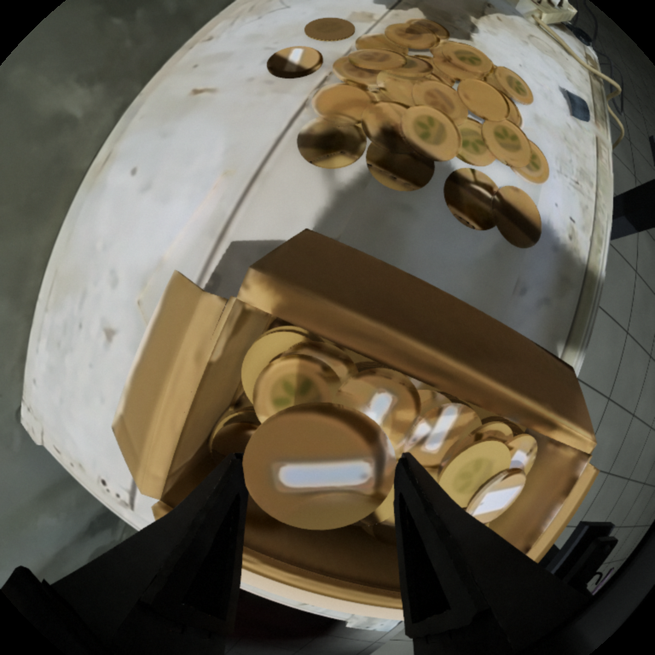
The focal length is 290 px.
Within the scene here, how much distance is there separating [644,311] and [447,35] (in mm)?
1476

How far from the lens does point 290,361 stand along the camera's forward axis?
0.164 meters

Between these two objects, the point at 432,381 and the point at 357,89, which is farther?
the point at 357,89

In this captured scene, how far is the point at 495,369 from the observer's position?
0.126m

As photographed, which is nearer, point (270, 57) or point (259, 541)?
point (259, 541)

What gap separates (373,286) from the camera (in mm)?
137

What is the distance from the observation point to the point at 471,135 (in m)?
0.191

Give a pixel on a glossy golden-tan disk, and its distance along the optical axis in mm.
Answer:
[341, 454], 91 mm

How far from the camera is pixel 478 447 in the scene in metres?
0.147

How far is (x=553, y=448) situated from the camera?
0.154 meters

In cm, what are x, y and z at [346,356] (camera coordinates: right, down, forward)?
(1.1, 1.7, 16.6)

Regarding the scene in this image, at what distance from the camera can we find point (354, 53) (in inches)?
7.30

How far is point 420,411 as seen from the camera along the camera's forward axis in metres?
0.163

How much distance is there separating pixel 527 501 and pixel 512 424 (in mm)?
63

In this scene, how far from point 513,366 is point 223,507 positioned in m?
0.148

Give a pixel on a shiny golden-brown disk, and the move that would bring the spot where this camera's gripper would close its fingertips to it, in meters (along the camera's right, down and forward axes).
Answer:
(513, 216), offset (0.154, -0.140, 0.095)

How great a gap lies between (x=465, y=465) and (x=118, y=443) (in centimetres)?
21.9

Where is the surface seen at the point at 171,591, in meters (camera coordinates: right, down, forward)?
(-0.031, 0.053, 0.035)

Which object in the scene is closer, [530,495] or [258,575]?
[258,575]
